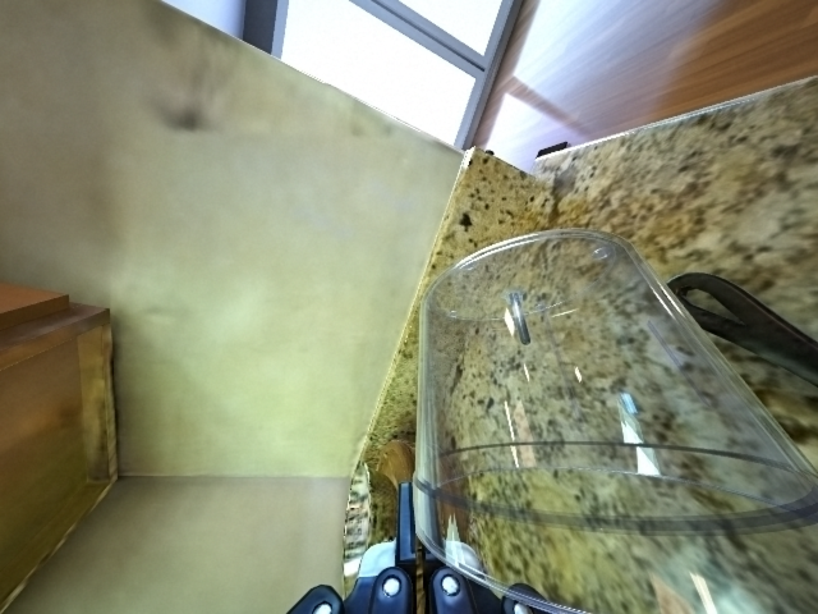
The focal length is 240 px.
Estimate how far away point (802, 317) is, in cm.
12.0
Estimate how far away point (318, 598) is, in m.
0.07
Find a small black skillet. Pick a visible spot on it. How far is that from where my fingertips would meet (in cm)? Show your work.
Where the fingertips would meet: at (416, 500), depth ~ 11.3 cm
Small black skillet: at (796, 351), depth ~ 10.2 cm
Forward = object depth - fingertip depth = 10.2 - 11.3 = -1.1 cm
Right of the fingertips ~ 16.4 cm
Down from the fingertips ~ -7.3 cm
Distance = sqrt(forward**2 + right**2 + down**2) = sqrt((-1.1)**2 + 16.4**2 + (-7.3)**2) = 18.0 cm
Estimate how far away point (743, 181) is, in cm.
14.9
